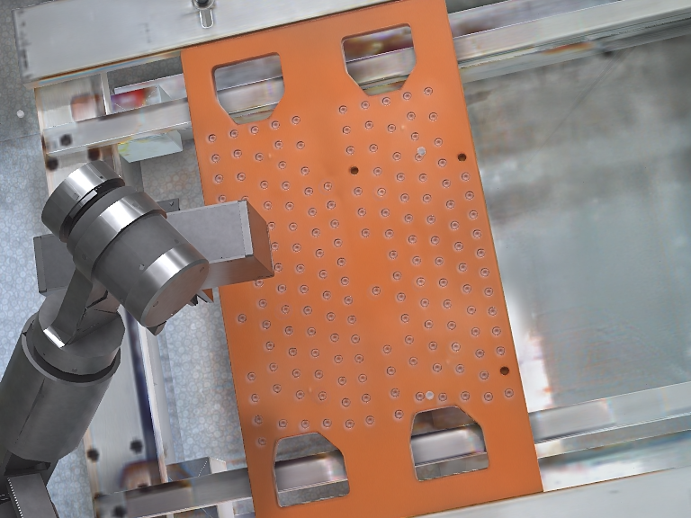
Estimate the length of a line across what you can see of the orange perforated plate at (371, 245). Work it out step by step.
Actual size ≈ 24.2 cm
Edges: (219, 296), (493, 241)
Size in pixels = √((493 - 219)² + (296 - 241)²) = 279 px
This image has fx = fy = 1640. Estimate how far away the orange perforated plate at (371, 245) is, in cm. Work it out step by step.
Distance = focal length · actual size / size in pixels = 1640 · 24.2 / 279 = 142.3 cm
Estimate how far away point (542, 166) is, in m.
1.57
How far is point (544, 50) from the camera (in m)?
1.54
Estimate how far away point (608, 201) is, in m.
1.55
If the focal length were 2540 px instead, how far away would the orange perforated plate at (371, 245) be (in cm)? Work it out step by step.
Distance = focal length · actual size / size in pixels = 2540 · 24.2 / 279 = 220.3 cm
